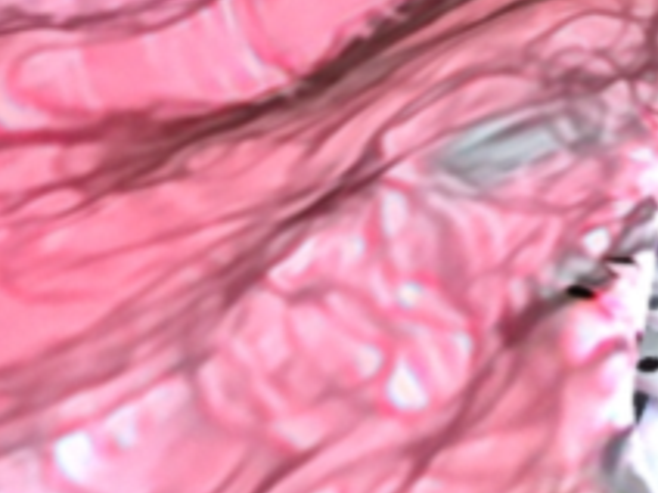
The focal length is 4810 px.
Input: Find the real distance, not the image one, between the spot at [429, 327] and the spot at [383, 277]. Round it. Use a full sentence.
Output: The estimated distance from the spot at [383, 277] to the spot at [429, 327] is 3 centimetres.
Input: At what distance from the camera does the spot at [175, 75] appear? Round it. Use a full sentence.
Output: Seen from the camera, the spot at [175, 75] lies at a depth of 164 centimetres.
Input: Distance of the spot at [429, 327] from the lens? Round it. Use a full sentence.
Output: The z-distance from the camera to the spot at [429, 327] is 155 centimetres.
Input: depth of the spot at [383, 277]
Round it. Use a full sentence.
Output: From where the picture was taken, the spot at [383, 277] is about 157 centimetres away.
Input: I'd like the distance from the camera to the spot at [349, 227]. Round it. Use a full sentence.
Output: In this image, the depth of the spot at [349, 227] is roughly 159 centimetres.
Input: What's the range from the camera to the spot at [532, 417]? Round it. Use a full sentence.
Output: Measured from the camera, the spot at [532, 417] is 153 centimetres away.
